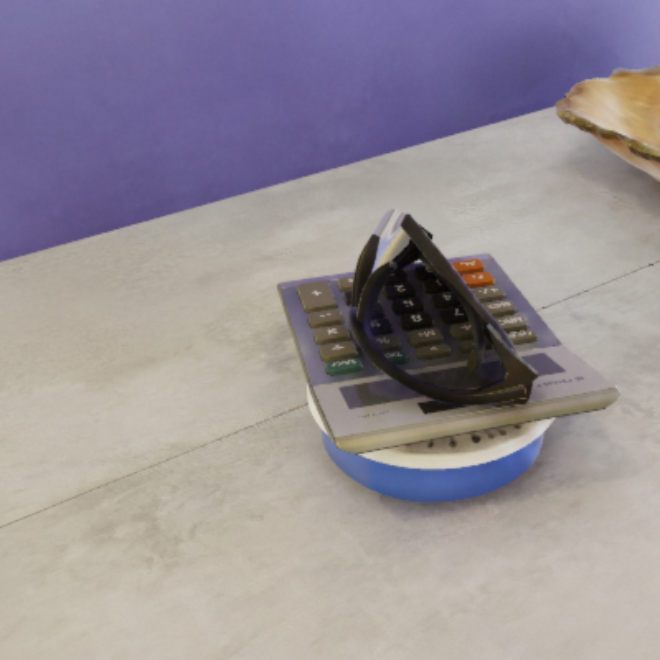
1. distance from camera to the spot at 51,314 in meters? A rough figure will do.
About 0.51 m.
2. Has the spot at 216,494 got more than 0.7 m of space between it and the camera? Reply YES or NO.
NO
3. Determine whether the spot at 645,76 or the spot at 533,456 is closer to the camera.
It's the spot at 533,456.
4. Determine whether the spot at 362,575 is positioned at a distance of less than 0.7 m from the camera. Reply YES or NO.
YES
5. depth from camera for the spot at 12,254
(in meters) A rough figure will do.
Close to 0.59 m.
